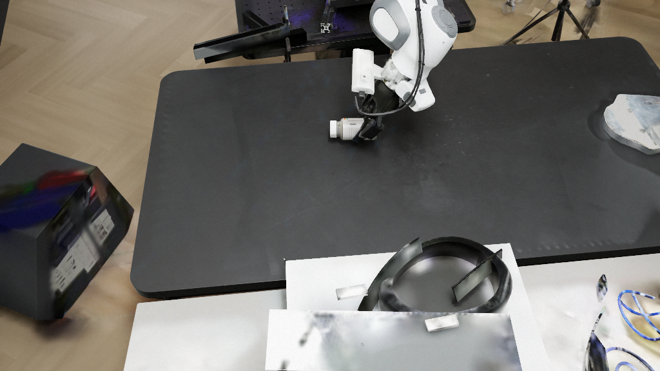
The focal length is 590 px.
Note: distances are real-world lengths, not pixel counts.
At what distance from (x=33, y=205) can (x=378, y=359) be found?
1.411 m

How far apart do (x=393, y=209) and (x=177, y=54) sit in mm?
1943

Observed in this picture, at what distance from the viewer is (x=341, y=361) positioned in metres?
0.788

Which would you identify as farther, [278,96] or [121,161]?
[121,161]

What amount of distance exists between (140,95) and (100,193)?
0.844 metres

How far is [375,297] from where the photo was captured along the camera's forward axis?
0.989 m

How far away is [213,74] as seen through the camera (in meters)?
1.575

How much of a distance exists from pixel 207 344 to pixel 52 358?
1.020 m

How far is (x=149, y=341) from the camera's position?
1.099 metres

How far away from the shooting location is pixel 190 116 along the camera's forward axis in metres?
1.468

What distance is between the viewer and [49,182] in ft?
6.079

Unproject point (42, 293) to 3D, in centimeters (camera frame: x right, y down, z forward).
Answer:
(-88.5, 33.2, 181.3)

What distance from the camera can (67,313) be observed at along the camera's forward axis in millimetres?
1947

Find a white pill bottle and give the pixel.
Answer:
[349, 129]

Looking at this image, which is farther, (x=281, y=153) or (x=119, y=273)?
(x=119, y=273)

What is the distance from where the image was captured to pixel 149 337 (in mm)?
1104

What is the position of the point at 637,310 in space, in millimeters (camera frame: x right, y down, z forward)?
(579, 235, 1111)
